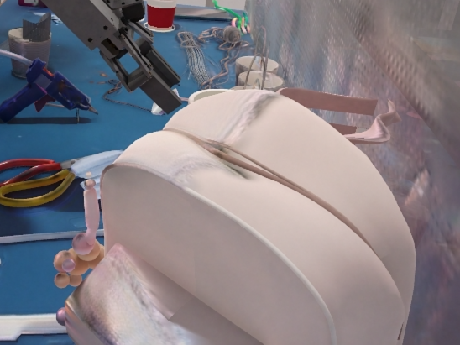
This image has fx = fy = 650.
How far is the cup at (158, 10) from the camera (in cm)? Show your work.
True size ≈ 6.2 cm
Edge pixels: (147, 10), (175, 10)
Apparent size = 175 - 147 = 28 px
Distance = focal length * true size / apparent size = 650 * 6.2 / 28 = 143.9 cm
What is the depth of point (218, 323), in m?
0.432
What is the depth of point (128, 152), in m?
0.460
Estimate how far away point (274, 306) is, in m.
0.395
